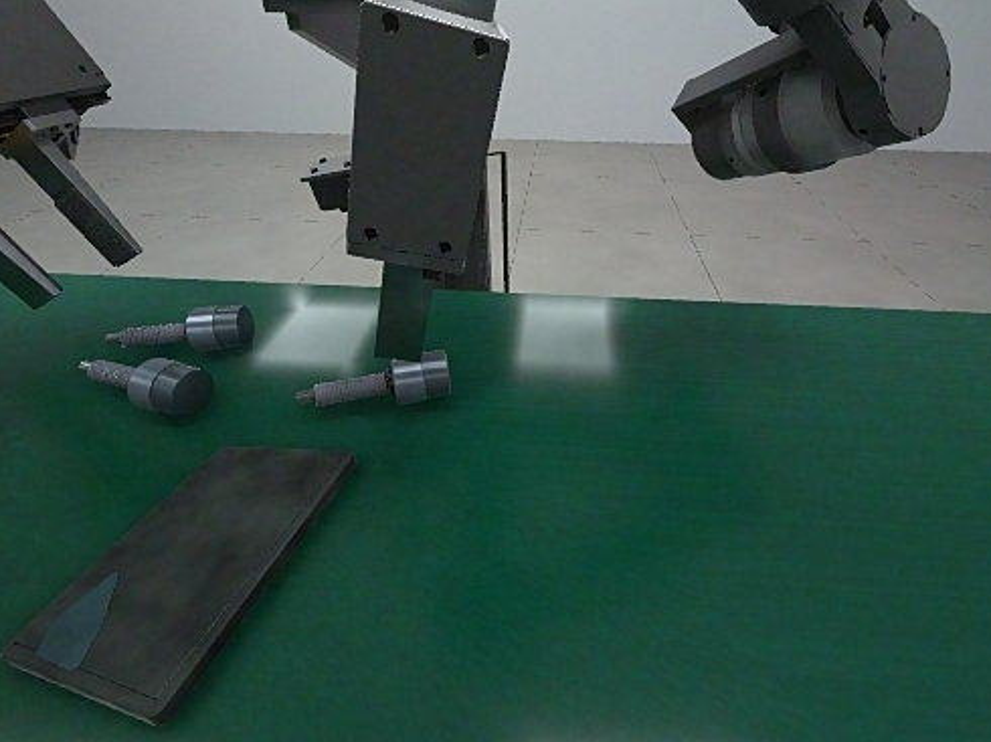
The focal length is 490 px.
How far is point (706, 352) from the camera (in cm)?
37.2
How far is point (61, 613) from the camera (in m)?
0.205
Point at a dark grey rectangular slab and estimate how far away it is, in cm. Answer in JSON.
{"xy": [185, 599], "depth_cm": 21.0}
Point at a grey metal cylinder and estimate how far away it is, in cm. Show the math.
Location: (419, 389)
Edges: (386, 384), (448, 371)
Apparent size = sqrt((448 - 386)**2 + (384 - 371)**2) = 63 px
Physical size ~ 3.9 cm
Distance = focal length * physical size / apparent size = 490 * 3.9 / 63 = 30.3 cm
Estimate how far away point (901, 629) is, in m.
0.213
